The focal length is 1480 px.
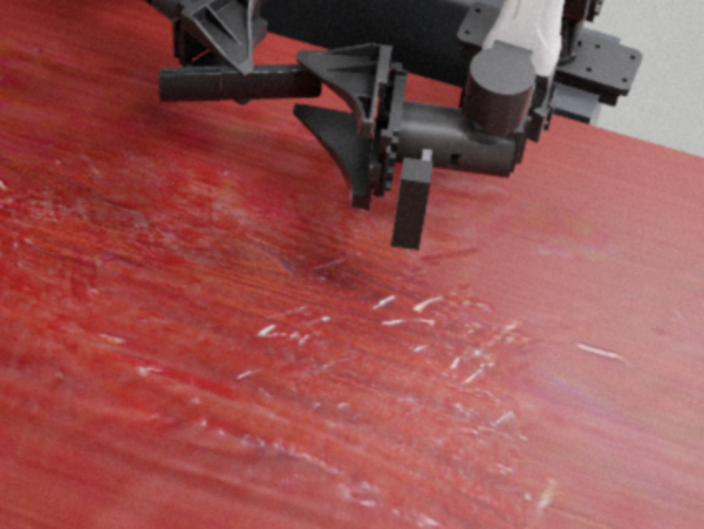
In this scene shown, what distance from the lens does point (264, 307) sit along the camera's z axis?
1.409m

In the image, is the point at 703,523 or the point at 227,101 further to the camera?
the point at 227,101

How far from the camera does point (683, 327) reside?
143.2cm

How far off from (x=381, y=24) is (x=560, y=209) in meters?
0.506

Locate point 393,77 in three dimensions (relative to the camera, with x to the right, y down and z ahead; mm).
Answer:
(38, -169, 1335)

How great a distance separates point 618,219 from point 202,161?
0.429m

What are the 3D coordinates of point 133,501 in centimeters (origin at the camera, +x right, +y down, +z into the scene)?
(-18.7, 20.2, 127.0)

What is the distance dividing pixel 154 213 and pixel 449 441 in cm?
37.9

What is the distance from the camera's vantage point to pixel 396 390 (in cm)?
136.2

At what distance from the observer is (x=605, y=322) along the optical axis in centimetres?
142.9

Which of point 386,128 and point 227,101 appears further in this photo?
point 227,101

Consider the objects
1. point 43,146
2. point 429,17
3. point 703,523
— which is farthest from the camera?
point 429,17

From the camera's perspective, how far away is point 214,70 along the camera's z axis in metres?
1.346

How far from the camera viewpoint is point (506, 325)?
1417mm

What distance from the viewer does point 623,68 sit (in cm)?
162.5

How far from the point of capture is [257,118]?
1.564 meters

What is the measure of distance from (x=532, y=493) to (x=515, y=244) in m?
0.281
